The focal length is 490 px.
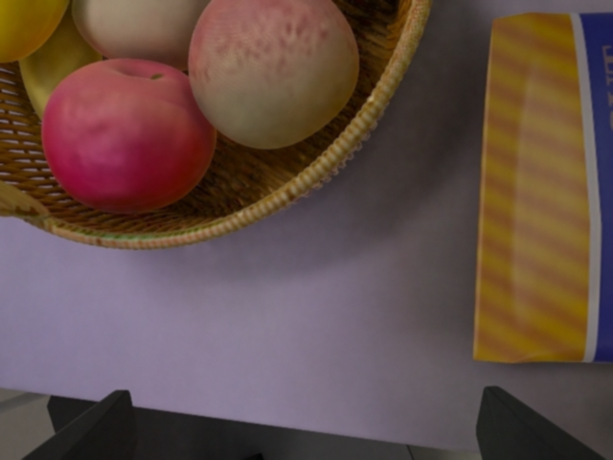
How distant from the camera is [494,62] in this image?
0.676 ft

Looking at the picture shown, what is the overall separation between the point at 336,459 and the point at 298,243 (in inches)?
23.85

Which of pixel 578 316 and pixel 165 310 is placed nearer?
pixel 578 316

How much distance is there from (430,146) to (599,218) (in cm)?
9.5

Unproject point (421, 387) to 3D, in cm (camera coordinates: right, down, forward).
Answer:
(6.1, 8.3, 25.7)

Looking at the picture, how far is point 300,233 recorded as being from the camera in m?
0.277

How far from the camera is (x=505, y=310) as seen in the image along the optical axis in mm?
200

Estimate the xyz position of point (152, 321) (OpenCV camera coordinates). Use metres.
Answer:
(-0.094, 0.056, 0.298)

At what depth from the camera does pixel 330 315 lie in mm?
270

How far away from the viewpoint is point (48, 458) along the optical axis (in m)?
0.075

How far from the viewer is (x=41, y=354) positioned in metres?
0.317

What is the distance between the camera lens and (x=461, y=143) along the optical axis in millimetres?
257

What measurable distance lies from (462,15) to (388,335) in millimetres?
175

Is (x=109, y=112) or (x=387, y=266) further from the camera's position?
(x=387, y=266)

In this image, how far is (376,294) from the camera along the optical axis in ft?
0.868

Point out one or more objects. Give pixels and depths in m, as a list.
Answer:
- red apple (136,155): 0.208 m

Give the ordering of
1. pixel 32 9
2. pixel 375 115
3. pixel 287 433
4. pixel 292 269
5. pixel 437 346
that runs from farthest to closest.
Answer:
1. pixel 287 433
2. pixel 292 269
3. pixel 437 346
4. pixel 32 9
5. pixel 375 115

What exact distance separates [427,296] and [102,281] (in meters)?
0.200
